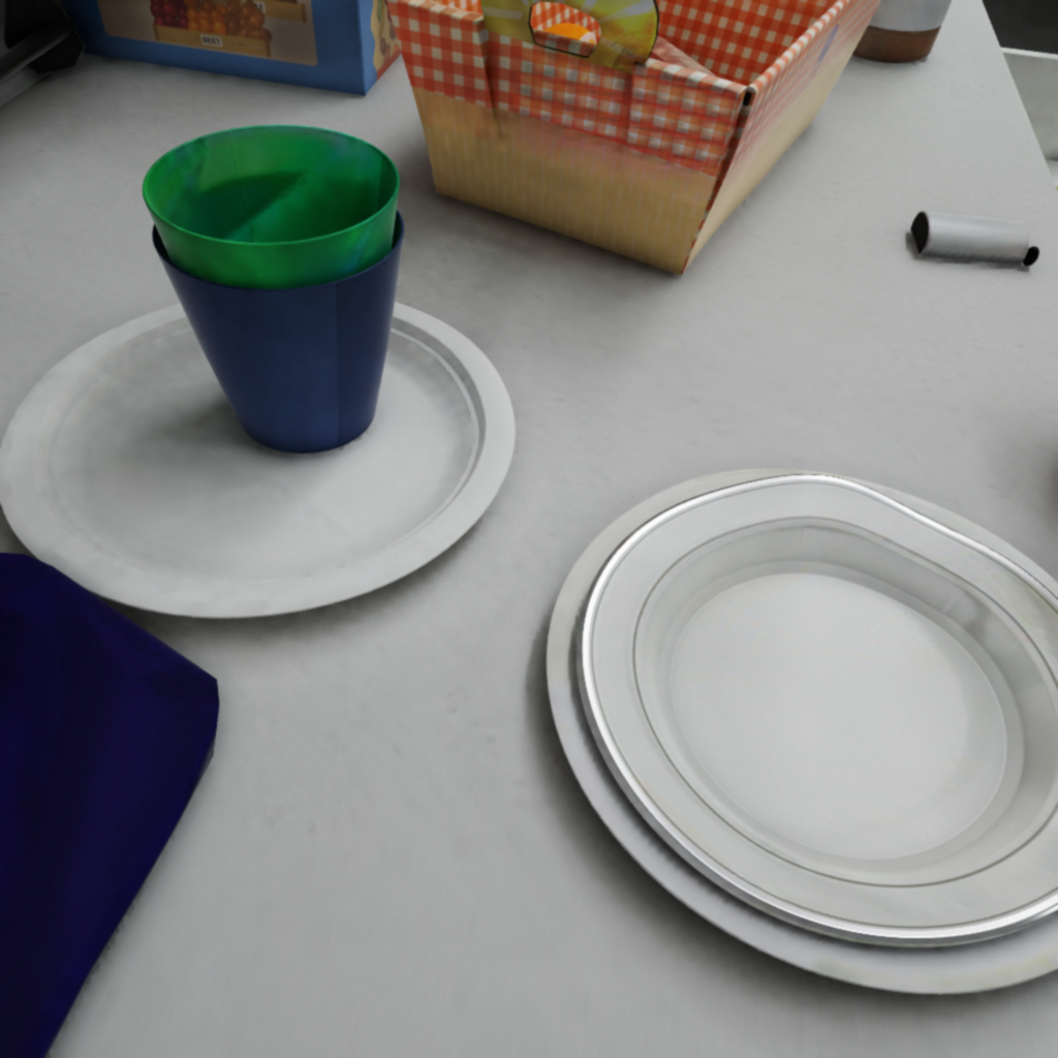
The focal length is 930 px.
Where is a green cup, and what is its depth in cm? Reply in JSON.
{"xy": [211, 200], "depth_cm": 32.4}
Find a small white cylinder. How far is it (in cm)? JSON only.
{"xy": [937, 236], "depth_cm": 47.1}
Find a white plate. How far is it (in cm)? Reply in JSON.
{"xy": [792, 720], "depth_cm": 27.7}
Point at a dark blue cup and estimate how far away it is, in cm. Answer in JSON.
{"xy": [288, 341], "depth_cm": 29.8}
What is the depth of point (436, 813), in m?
0.256
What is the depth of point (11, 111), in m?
0.530
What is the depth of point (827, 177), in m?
0.535
